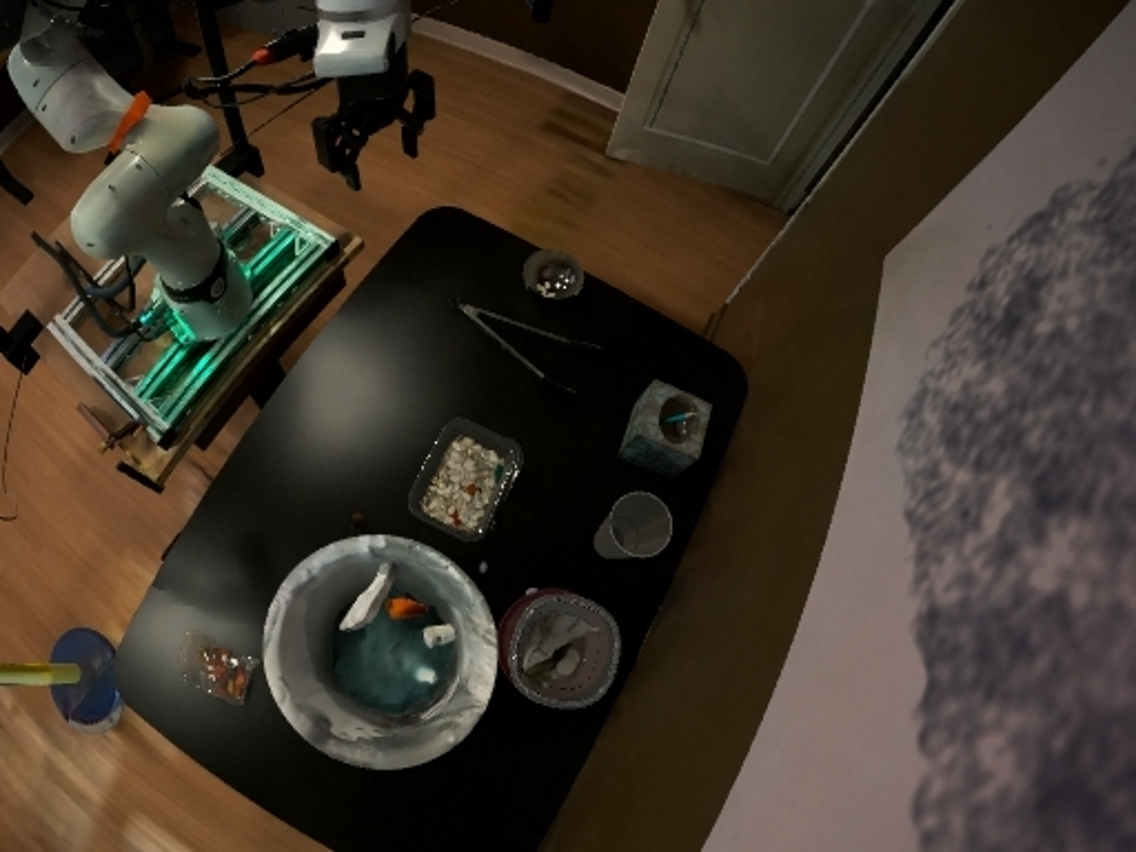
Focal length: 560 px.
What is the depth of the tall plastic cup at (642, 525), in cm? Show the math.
Physical size ~ 10.7 cm
Edges: (601, 525), (672, 525)
Size in pixels = 672 - 601 = 71 px
Depth = focal length * physical size / size in pixels = 560 * 10.7 / 71 = 84.4 cm
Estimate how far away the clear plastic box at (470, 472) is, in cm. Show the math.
Physical size ~ 18.5 cm
Edges: (442, 530), (491, 430)
Size in pixels = sqrt((491 - 442)**2 + (530 - 430)**2) = 111 px
Depth = focal length * physical size / size in pixels = 560 * 18.5 / 111 = 93.3 cm
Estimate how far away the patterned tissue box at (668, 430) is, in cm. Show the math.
Physical size ~ 13.6 cm
Edges: (630, 415), (703, 444)
Size in pixels = sqrt((703 - 630)**2 + (444 - 415)**2) = 79 px
Depth = focal length * physical size / size in pixels = 560 * 13.6 / 79 = 96.4 cm
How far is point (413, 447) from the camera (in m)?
0.96
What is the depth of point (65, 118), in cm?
42.2
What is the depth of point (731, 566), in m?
0.76
